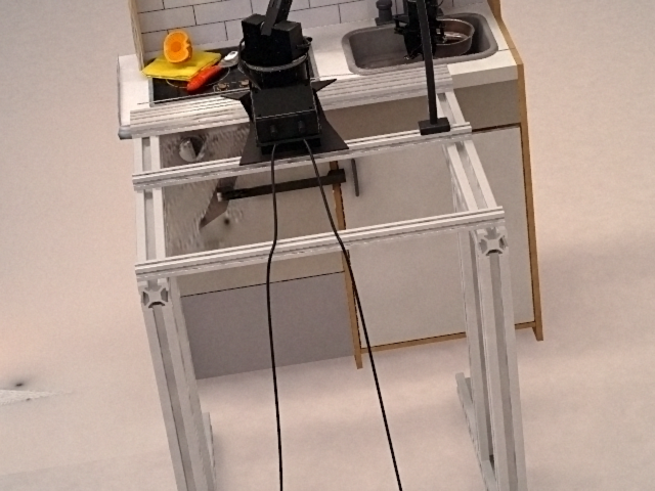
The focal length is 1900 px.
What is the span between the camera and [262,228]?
313.4 cm

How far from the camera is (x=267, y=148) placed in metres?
2.737

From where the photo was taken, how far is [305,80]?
2.806 m

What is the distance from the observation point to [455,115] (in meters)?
2.833

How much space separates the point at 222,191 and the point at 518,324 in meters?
0.584

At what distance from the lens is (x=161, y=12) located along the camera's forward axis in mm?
3217

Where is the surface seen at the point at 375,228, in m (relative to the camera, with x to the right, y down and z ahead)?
(0.063, -0.022, 2.529)

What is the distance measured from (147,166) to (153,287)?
0.357m

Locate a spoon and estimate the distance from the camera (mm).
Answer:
[194,84], 3081 mm

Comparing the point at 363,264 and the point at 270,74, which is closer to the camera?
the point at 270,74

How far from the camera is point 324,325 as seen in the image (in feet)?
10.625

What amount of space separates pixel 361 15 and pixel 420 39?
17.1 cm

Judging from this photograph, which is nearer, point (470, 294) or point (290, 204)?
point (470, 294)

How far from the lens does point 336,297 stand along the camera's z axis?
3213mm

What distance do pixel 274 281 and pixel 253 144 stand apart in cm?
46.1

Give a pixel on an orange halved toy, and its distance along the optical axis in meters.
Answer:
[178, 40], 3.155 meters

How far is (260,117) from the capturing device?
8.890ft

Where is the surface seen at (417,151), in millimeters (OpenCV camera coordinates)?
(146, -152, 3093)
